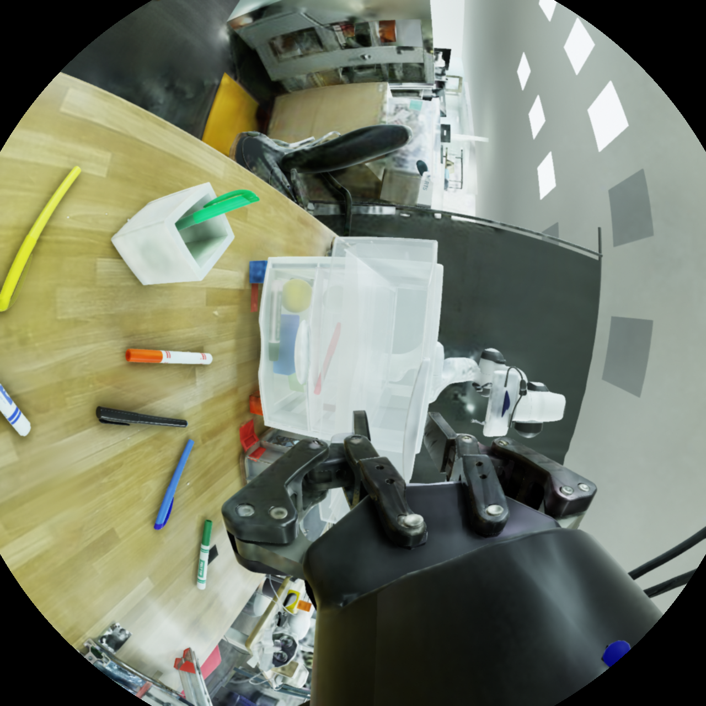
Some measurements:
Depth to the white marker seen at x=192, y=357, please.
31.5 centimeters

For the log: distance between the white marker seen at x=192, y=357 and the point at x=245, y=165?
99.4 centimeters

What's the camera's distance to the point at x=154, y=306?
25.9 centimeters

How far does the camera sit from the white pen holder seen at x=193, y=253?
24.1 centimeters

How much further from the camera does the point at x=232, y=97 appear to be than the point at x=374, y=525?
92.8 centimeters

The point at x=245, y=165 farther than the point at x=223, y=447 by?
49.5 centimeters

